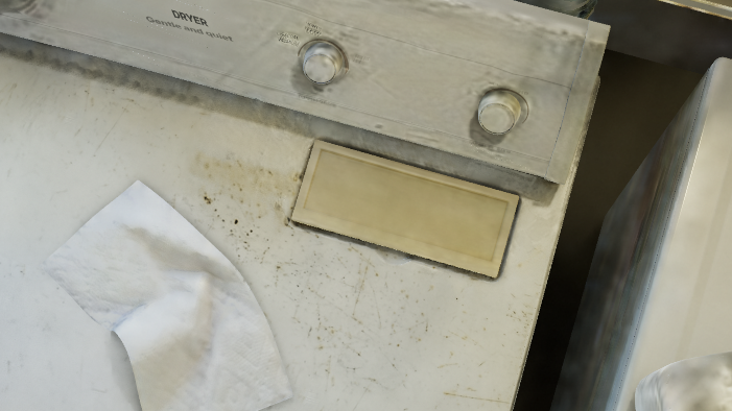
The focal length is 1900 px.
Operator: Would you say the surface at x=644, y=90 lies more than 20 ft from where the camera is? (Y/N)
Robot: N
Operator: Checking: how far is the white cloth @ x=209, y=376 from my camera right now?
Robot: approximately 6.3 ft
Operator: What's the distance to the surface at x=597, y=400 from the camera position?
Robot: approximately 6.9 ft
